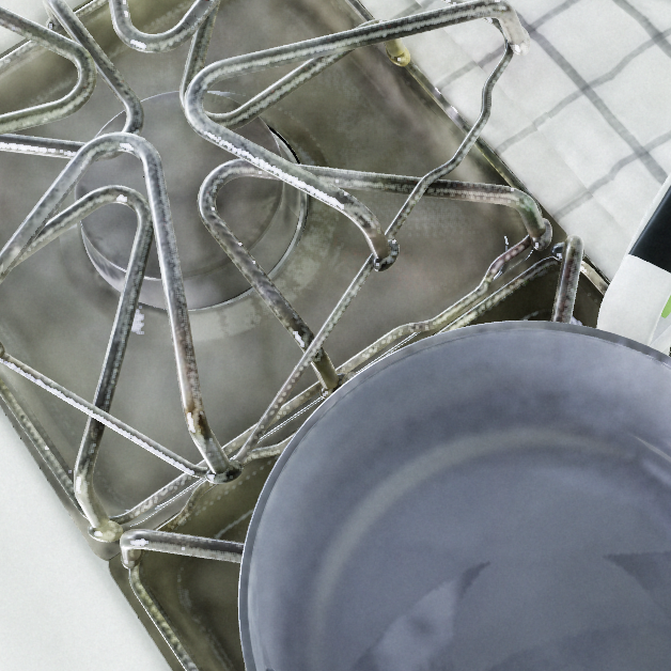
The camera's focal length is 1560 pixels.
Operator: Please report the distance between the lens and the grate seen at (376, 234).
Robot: 0.563 m
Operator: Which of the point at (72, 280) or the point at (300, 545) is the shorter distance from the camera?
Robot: the point at (300, 545)
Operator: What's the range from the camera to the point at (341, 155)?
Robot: 0.670 m
